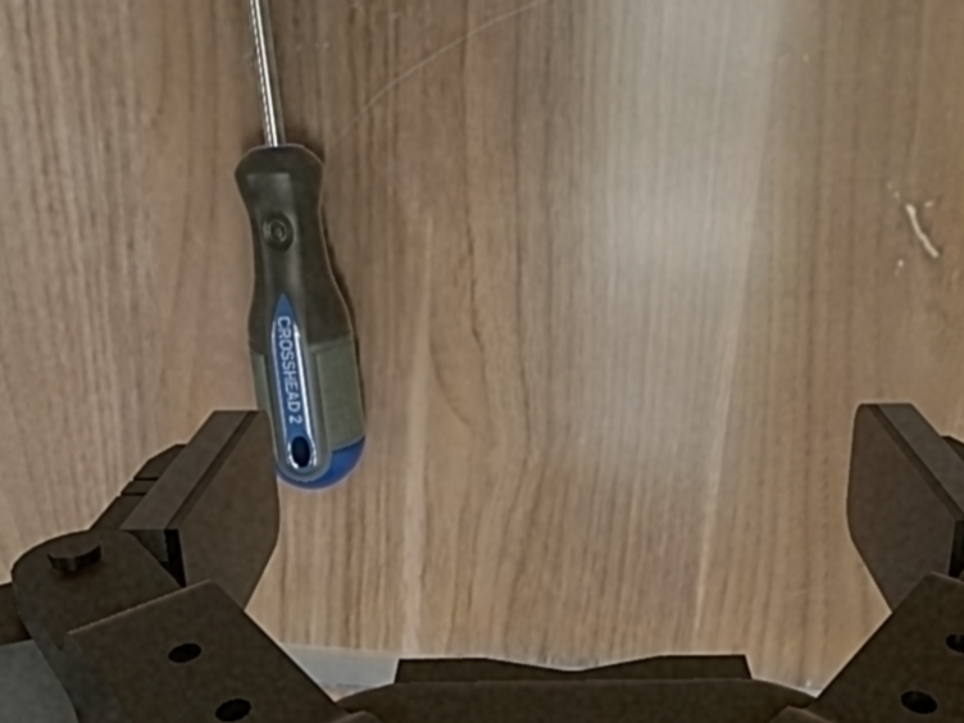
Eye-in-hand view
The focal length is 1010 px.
Input: What planar move lines the claw up with the spot at pixel (5, 13), no forward motion?
Output: You'd go 0.171 m to the left and 0.061 m up.
Input: What planar move lines the claw up with the spot at pixel (486, 644), no forward motion?
Output: You'd go 0.026 m to the left and 0.171 m down.
Input: tcp to the screwdriver at pixel (285, 321) along the approach axis, how far
Output: Estimated 0.157 m.
Input: Would the hand remain short of the spot at pixel (5, 13) following a 0.1 m forward move along its axis?
Output: yes
